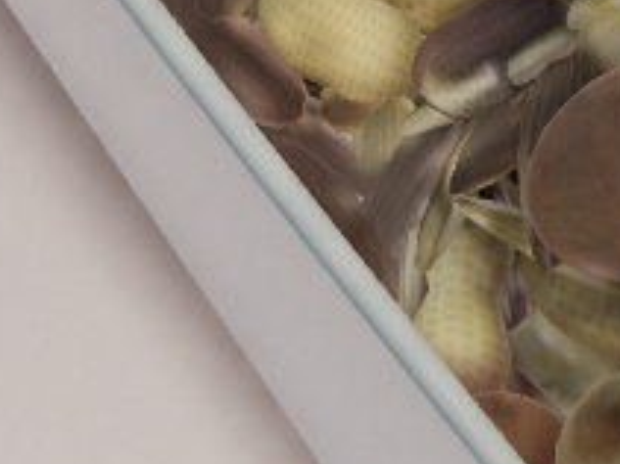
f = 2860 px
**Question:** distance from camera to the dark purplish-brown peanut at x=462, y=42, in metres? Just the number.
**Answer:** 0.276

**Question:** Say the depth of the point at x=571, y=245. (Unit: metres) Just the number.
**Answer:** 0.264

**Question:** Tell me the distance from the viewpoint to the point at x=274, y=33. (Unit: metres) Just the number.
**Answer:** 0.282

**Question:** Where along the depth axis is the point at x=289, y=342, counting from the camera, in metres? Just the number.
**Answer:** 0.245

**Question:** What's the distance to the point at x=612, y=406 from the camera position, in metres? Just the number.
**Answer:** 0.261

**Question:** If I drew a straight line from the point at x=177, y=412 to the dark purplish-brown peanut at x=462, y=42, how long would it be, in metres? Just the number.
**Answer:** 0.056

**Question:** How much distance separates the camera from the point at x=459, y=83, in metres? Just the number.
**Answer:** 0.276

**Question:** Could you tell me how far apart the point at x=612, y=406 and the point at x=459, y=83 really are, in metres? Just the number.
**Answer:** 0.036

